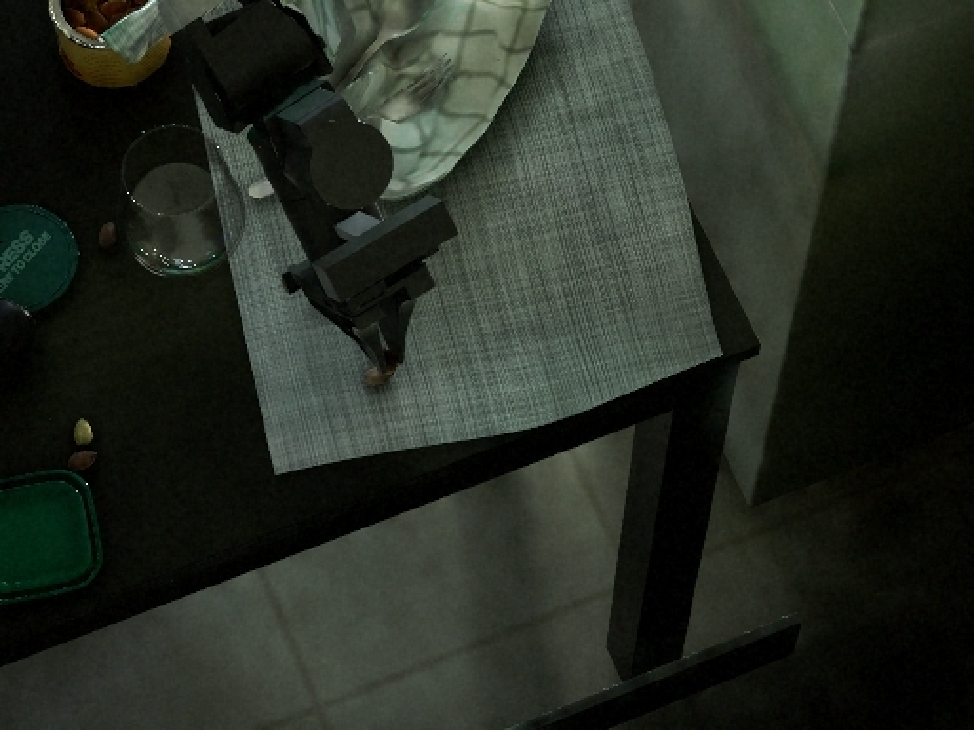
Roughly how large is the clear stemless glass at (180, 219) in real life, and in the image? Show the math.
Actual span ≈ 10.9 cm
Opposite edges: (174, 278), (190, 126)
Span in pixels = sqrt((190 - 174)^2 + (278 - 126)^2) = 153 px
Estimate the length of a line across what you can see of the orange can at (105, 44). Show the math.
Actual span ≈ 8.2 cm
Opposite edges: (59, 44), (170, 44)
Span in pixels = 170 - 59 = 111 px
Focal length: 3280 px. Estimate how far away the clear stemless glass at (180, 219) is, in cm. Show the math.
Depth = focal length * actual span / span in pixels = 3280 * 10.9 / 153 = 233.7 cm
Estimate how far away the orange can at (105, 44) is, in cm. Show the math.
Depth = focal length * actual span / span in pixels = 3280 * 8.2 / 111 = 242.3 cm
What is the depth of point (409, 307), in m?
2.202
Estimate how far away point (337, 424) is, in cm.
228.1
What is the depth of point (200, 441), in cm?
227.6
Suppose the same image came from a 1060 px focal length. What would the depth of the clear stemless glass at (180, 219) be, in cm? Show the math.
Depth = focal length * actual span / span in pixels = 1060 * 10.9 / 153 = 75.5 cm
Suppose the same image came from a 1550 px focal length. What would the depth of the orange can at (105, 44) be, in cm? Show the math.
Depth = focal length * actual span / span in pixels = 1550 * 8.2 / 111 = 114.5 cm
